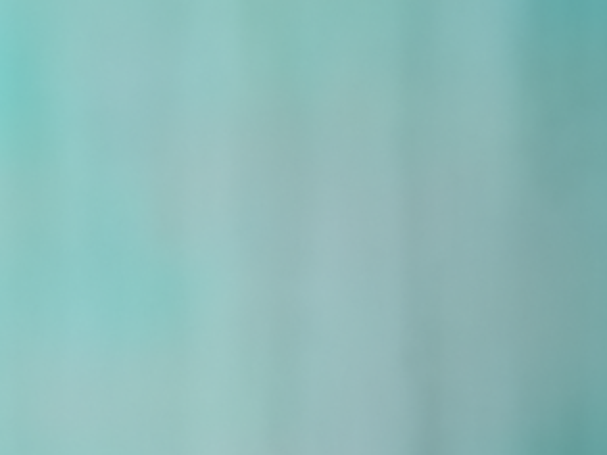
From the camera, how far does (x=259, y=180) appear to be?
0.172ft

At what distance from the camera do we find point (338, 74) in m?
0.052

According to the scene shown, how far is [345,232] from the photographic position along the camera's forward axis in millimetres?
52

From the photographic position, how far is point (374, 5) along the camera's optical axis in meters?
0.052

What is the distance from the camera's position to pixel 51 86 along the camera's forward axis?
0.180ft

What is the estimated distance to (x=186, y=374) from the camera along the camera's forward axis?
5.3 centimetres

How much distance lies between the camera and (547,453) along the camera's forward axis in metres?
0.051

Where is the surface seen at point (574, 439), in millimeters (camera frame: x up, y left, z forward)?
(-6, -8, 51)

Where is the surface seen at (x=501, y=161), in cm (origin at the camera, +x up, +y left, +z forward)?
(0.2, -0.6, 5.2)

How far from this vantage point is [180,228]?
53 mm

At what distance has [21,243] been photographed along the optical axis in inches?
2.16

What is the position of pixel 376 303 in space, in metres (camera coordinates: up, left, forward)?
(-0.002, -0.002, 0.052)
